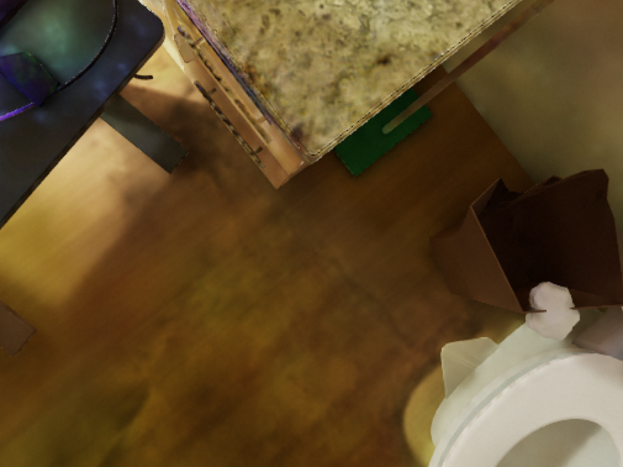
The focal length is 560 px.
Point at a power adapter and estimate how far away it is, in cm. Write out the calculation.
Position in the image: (38, 88)
Opposite edges: (5, 55), (50, 95)
Apparent span = sqrt((50 - 5)^2 + (95 - 55)^2) = 60 px
Physical span ≈ 6.6 cm
Depth = focal length * physical span / apparent span = 560 * 6.6 / 60 = 61.6 cm
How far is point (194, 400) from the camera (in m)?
1.324
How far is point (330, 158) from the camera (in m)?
1.410
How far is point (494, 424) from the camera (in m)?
1.036
